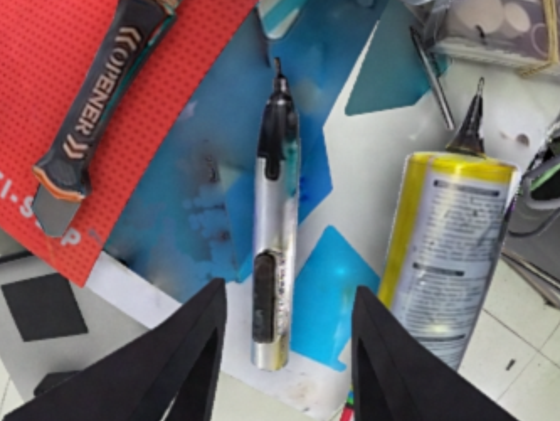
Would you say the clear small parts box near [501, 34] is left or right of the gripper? Right.
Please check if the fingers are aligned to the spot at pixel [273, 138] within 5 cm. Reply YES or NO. YES.
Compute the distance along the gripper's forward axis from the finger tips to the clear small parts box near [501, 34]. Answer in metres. Roughly 0.072 m.
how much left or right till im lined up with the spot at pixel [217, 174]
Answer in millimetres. 33 mm to the left.
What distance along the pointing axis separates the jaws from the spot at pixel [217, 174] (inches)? Roughly 2.5 in.
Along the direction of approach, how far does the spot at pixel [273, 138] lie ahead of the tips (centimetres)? Roughly 5.5 cm.
